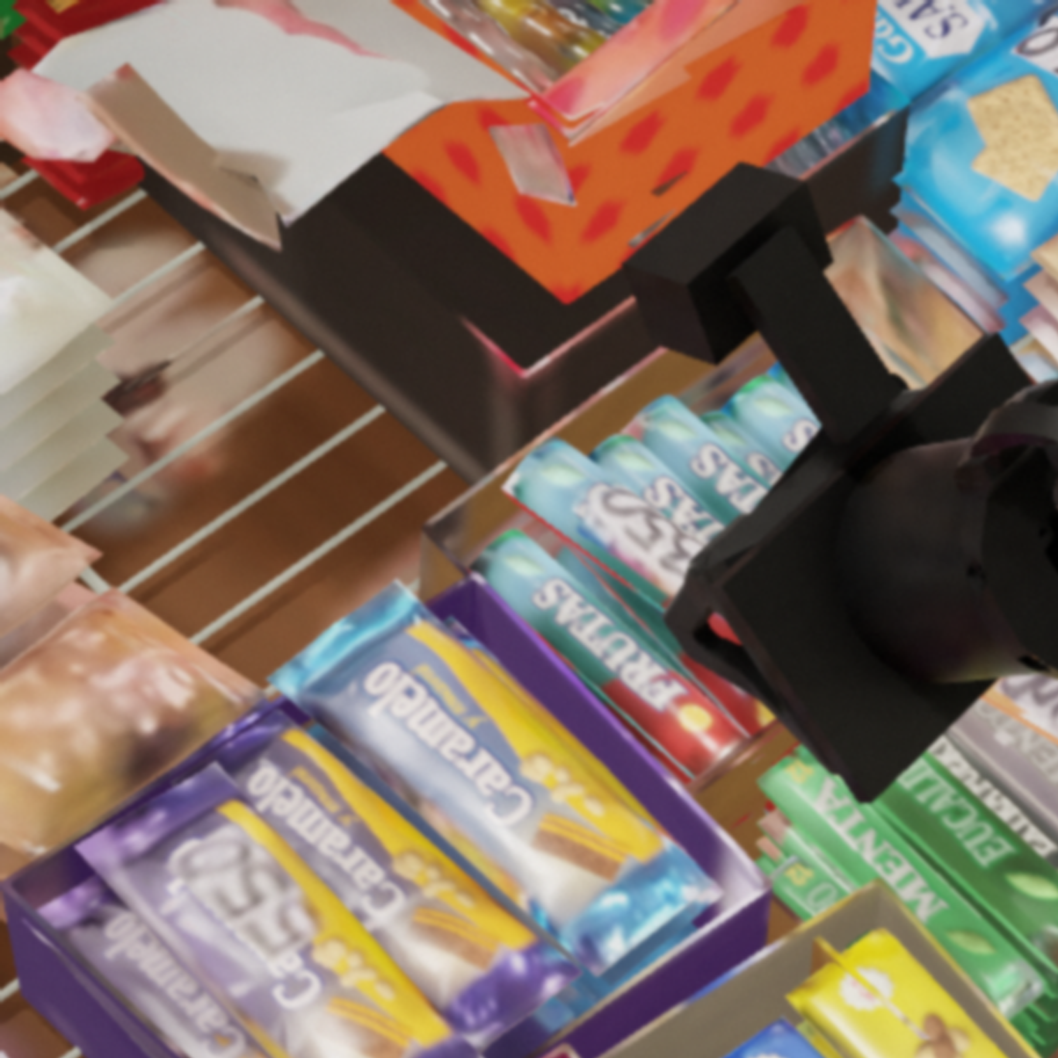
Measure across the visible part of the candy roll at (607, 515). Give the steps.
Real size ≈ 2.1 cm
Endpoints: (581, 552), (628, 488)
Apparent size = √((628 - 581)² + (552 - 488)²) = 79 px
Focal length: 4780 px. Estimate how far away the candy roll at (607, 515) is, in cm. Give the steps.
Depth = focal length × real size / apparent size = 4780 × 2.1 / 79 = 127.1 cm
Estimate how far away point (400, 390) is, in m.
1.339
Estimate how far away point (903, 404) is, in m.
1.155
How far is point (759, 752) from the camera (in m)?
1.246
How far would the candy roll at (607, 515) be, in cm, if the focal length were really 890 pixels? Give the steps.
Depth = focal length × real size / apparent size = 890 × 2.1 / 79 = 23.7 cm
